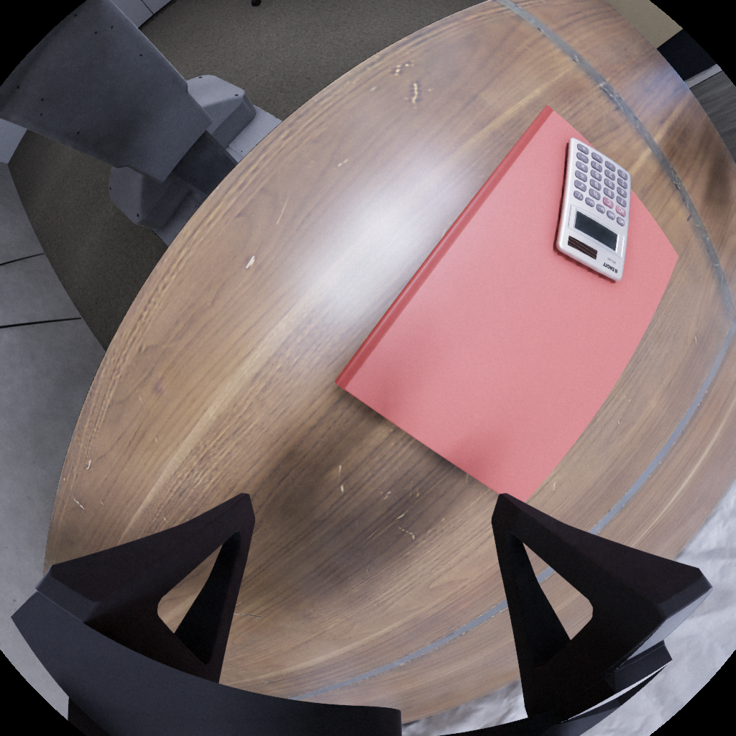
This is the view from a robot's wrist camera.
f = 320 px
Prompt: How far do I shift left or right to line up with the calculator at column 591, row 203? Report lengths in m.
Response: Right 0.137 meters

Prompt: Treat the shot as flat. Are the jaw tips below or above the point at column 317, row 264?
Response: Below

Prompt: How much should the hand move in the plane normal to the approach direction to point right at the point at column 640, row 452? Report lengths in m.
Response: Right 0.269 meters, down 0.070 meters

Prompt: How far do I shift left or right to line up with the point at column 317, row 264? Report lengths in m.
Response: Left 0.037 meters

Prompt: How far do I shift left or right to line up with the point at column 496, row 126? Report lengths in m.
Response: Right 0.092 meters

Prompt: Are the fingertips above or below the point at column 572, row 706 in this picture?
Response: Above

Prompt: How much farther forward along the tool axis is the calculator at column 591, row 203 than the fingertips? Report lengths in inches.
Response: 3.5 inches

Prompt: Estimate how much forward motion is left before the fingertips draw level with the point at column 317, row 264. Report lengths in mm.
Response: 128 millimeters

